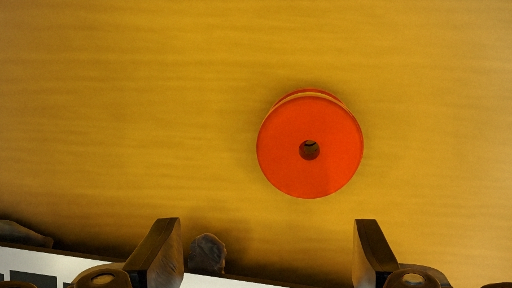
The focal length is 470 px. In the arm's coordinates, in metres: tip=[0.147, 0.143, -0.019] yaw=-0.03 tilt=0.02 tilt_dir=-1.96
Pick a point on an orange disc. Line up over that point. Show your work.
Orange disc: pixel (285, 130)
Spot straight below the gripper: (274, 185)
Error right in the picture ~ 0.005 m
Error up in the picture ~ 0.033 m
Picture right, in the arm's axes = (cos(yaw), sin(yaw)) = (cos(-0.03), sin(-0.03)) = (1.000, -0.030)
Picture up, in the arm's axes = (-sin(yaw), cos(yaw)) = (0.030, 1.000)
Move = error right * picture right + error up * picture up = 0.005 * (1.000, -0.030) + 0.033 * (0.030, 1.000) = (0.006, 0.033) m
Goal = tip + move = (0.147, 0.143) + (0.006, 0.033) = (0.153, 0.176) m
Length of the move = sqrt(0.006**2 + 0.033**2) = 0.034 m
Already lined up (within 0.02 m)? 0.034 >= 0.02, so no
